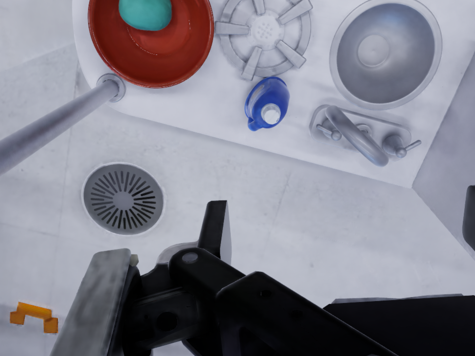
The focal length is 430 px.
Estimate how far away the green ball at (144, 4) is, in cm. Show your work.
Physical size ≈ 6.6 cm
Edges: (118, 4), (171, 4)
Size in the image = 171 - 118 = 53 px
Distance = focal length · physical size / size in the image = 430 · 6.6 / 53 = 53.5 cm
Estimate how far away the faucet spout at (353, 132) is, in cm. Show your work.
Physical size ≈ 10.6 cm
Edges: (328, 106), (386, 165)
Size in the image = √((386 - 328)² + (165 - 106)²) = 83 px
Distance = focal length · physical size / size in the image = 430 · 10.6 / 83 = 54.9 cm
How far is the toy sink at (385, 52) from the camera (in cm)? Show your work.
Physical size ≈ 16.6 cm
Edges: (329, 52), (441, 52)
Size in the image = 441 - 329 = 112 px
Distance = focal length · physical size / size in the image = 430 · 16.6 / 112 = 63.7 cm
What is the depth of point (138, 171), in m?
1.170
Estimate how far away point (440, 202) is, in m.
0.619
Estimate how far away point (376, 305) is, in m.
0.094
